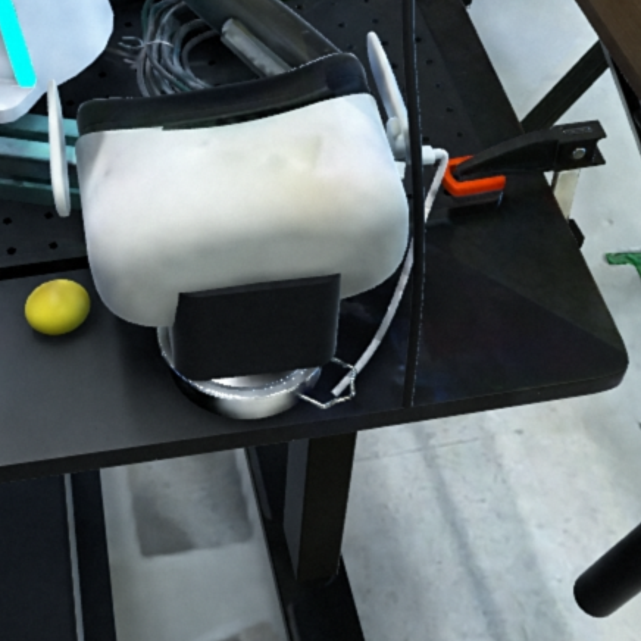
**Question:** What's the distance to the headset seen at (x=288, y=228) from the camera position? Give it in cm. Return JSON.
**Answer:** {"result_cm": 63}

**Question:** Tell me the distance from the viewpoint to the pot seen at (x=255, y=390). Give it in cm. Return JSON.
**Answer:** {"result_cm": 70}

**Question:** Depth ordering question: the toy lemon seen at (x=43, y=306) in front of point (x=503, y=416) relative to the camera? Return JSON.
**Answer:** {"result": true}

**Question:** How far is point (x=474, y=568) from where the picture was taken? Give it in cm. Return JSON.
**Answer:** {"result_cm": 148}

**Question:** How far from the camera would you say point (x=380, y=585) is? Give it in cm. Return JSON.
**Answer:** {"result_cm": 146}

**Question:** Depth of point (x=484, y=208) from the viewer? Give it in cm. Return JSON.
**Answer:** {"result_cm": 83}

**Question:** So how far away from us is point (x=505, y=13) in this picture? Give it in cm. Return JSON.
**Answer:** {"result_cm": 214}

